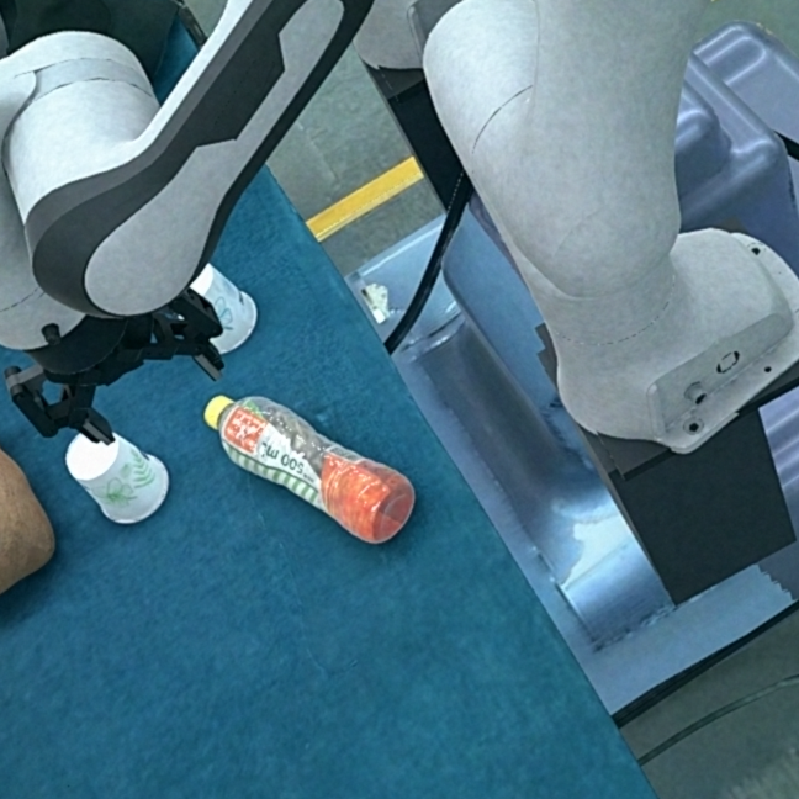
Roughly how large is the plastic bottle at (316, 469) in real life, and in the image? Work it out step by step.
Physical size ≈ 19.6 cm
Edges: (220, 414), (405, 520)
Size in the image = √((405 - 220)² + (520 - 414)²) = 213 px
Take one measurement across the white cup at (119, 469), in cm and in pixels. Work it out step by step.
Physical size ≈ 6.0 cm
Edges: (92, 496), (139, 450)
Size in the image = √((139 - 92)² + (496 - 450)²) = 66 px
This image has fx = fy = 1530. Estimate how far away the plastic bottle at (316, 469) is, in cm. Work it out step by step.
Depth = focal length × physical size / size in the image = 1530 × 19.6 / 213 = 140.8 cm
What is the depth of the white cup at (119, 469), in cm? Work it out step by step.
Depth = focal length × physical size / size in the image = 1530 × 6.0 / 66 = 139.1 cm
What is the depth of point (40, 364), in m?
0.997
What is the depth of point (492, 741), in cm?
121.7
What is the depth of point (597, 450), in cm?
130.8
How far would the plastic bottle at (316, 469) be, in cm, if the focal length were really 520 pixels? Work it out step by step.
Depth = focal length × physical size / size in the image = 520 × 19.6 / 213 = 47.8 cm
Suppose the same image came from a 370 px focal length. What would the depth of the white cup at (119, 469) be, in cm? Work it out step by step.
Depth = focal length × physical size / size in the image = 370 × 6.0 / 66 = 33.6 cm
